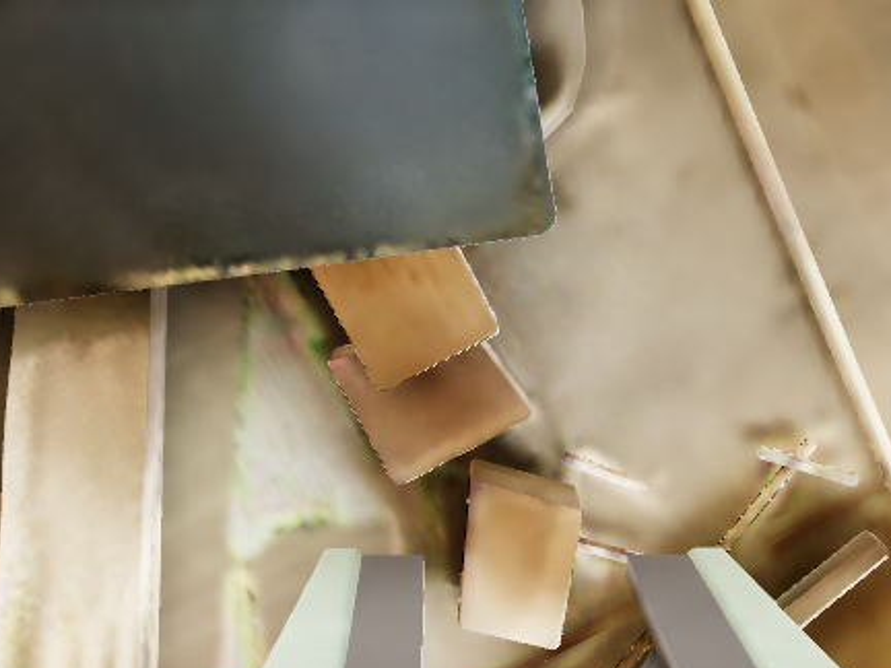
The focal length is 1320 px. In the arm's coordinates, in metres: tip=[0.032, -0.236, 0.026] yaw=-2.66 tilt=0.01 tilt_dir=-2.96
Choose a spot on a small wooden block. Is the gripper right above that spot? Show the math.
Small wooden block: at (516, 570)
Going straight down, the gripper lands at: (519, 617)
Offset right in the picture ≈ 0.000 m
Offset up in the picture ≈ 0.006 m
Picture right, in the arm's axes = (cos(yaw), sin(yaw)) = (cos(-2.66), sin(-2.66)) = (-0.886, -0.463)
Picture up, in the arm's axes = (-sin(yaw), cos(yaw)) = (0.463, -0.886)
Move = offset right * picture right + offset up * picture up = 0.000 * (-0.886, -0.463) + 0.006 * (0.463, -0.886) = (0.003, -0.005) m
New position = tip + move = (0.032, -0.236) + (0.003, -0.005) = (0.035, -0.241) m
Length of the move = sqrt(0.003^2 + (-0.005)^2) = 0.006 m
Lined up (within 0.02 m)? 0.006 < 0.02, so yes
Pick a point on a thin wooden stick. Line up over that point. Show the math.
Thin wooden stick: at (755, 143)
Going straight down, the gripper lands at: (519, 617)
Offset right in the picture ≈ 0.030 m
Offset up in the picture ≈ 0.059 m
Picture right, in the arm's axes = (cos(yaw), sin(yaw)) = (cos(-2.66), sin(-2.66)) = (-0.886, -0.463)
Picture up, in the arm's axes = (-sin(yaw), cos(yaw)) = (0.463, -0.886)
Move = offset right * picture right + offset up * picture up = 0.030 * (-0.886, -0.463) + 0.059 * (0.463, -0.886) = (0.001, -0.066) m
New position = tip + move = (0.032, -0.236) + (0.001, -0.066) = (0.033, -0.302) m
Length of the move = sqrt(0.001^2 + (-0.066)^2) = 0.066 m
Lined up to begin with (within 0.02 m)? 0.066 >= 0.02, so no
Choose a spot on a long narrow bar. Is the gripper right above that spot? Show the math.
Long narrow bar: at (813, 594)
Going straight down, the gripper lands at: (519, 617)
Offset right in the picture ≈ 0.039 m
Offset up in the picture ≈ 0.001 m
Picture right, in the arm's axes = (cos(yaw), sin(yaw)) = (cos(-2.66), sin(-2.66)) = (-0.886, -0.463)
Picture up, in the arm's axes = (-sin(yaw), cos(yaw)) = (0.463, -0.886)
Move = offset right * picture right + offset up * picture up = 0.039 * (-0.886, -0.463) + 0.001 * (0.463, -0.886) = (-0.034, -0.019) m
New position = tip + move = (0.032, -0.236) + (-0.034, -0.019) = (-0.002, -0.255) m
Length of the move = sqrt((-0.034)^2 + (-0.019)^2) = 0.039 m
Lined up (within 0.02 m)? 0.039 >= 0.02, so no
